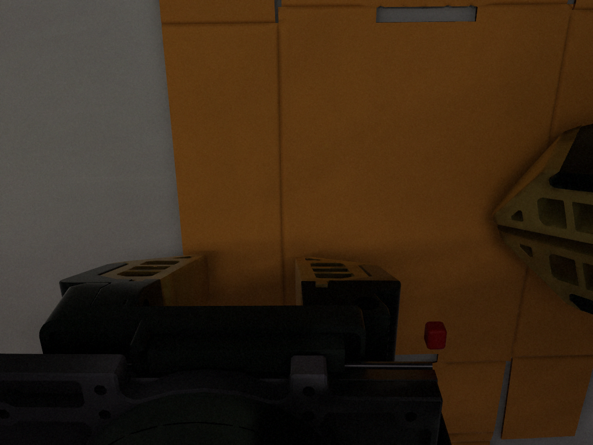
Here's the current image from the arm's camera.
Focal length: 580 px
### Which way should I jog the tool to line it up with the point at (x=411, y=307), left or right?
right

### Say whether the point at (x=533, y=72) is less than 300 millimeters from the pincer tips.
Yep

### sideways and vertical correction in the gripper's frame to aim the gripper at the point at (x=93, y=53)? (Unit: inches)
left: 2.1; up: 2.9

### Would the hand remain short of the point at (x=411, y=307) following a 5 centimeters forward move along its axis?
Nope

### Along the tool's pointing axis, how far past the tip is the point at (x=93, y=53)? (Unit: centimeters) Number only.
1.8

